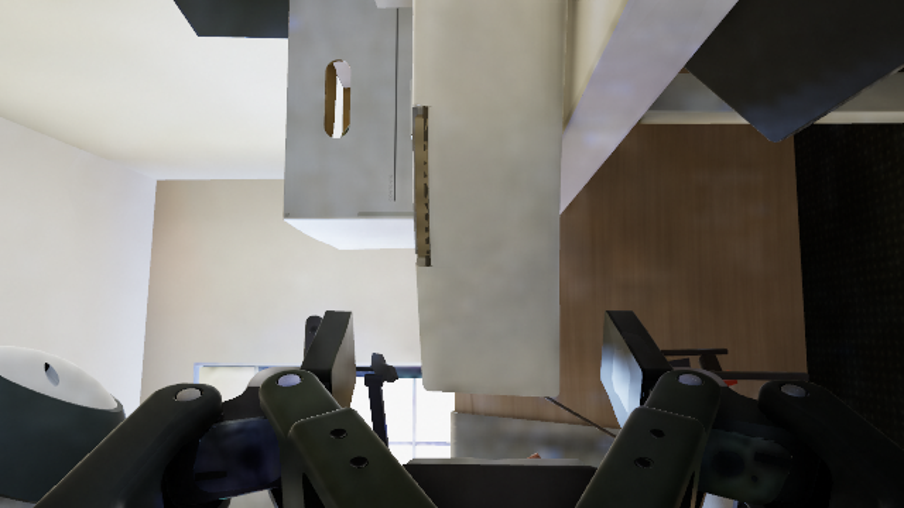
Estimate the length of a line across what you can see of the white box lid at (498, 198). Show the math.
Physical span ≈ 4.0 cm
Edge pixels: (412, 198), (560, 198)
Apparent span = 560 - 412 = 148 px
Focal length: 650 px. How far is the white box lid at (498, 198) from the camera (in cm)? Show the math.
Distance from the camera = focal length · physical span / apparent span = 650 · 4.0 / 148 = 17.6 cm
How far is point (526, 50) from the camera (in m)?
0.164
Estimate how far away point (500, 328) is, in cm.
18.7
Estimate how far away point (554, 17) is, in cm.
16.2
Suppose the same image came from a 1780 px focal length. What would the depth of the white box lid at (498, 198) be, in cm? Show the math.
Distance from the camera = focal length · physical span / apparent span = 1780 · 4.0 / 148 = 48.1 cm
